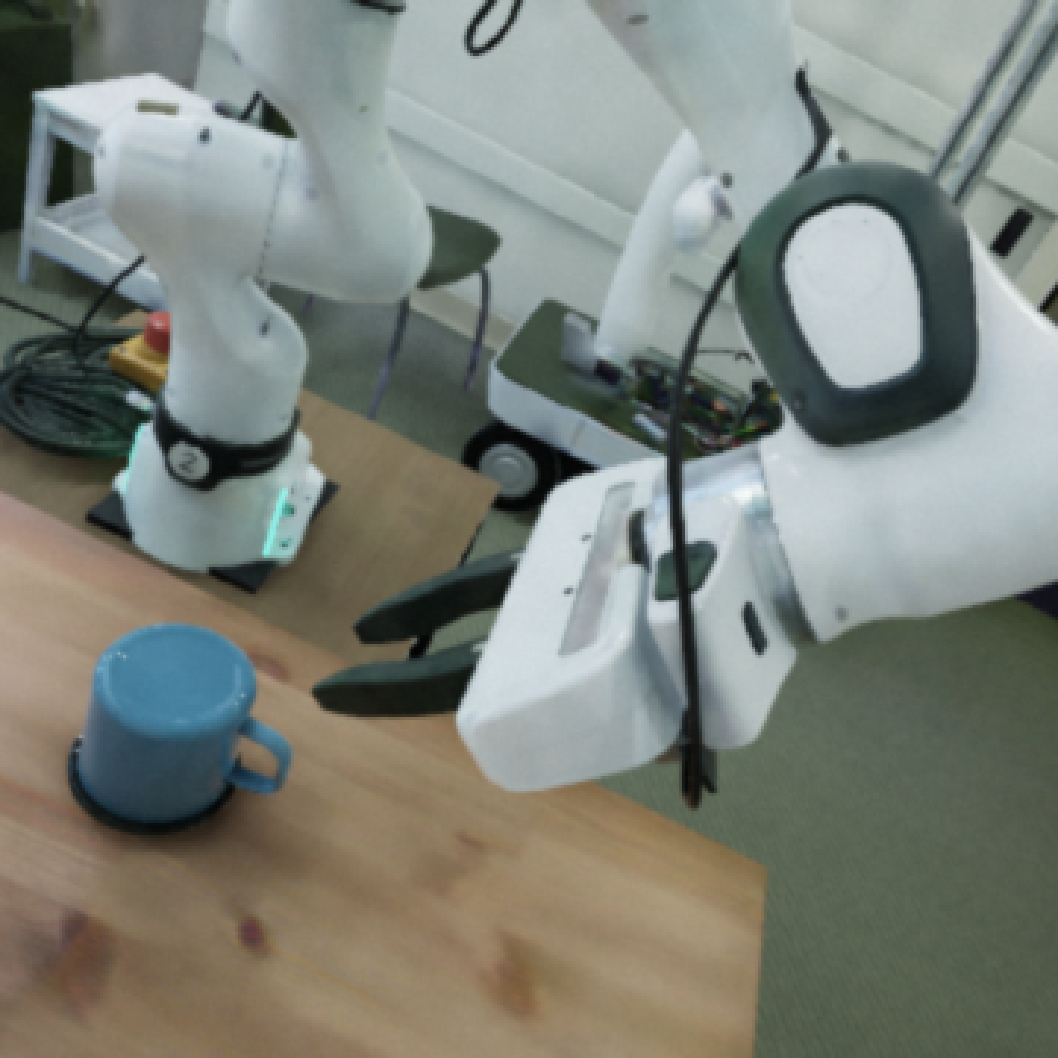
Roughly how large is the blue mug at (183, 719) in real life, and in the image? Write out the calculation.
Real span ≈ 11.4 cm
Opposite edges: (67, 770), (255, 689)
Span in the image = sqrt((255 - 67)^2 + (770 - 689)^2) = 205 px
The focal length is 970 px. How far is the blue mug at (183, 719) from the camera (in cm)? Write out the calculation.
Depth = focal length * real span / span in the image = 970 * 11.4 / 205 = 53.9 cm
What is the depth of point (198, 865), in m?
0.52
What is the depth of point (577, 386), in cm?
210.8
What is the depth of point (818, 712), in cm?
210.5
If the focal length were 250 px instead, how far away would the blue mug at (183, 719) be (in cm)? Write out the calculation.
Depth = focal length * real span / span in the image = 250 * 11.4 / 205 = 13.9 cm
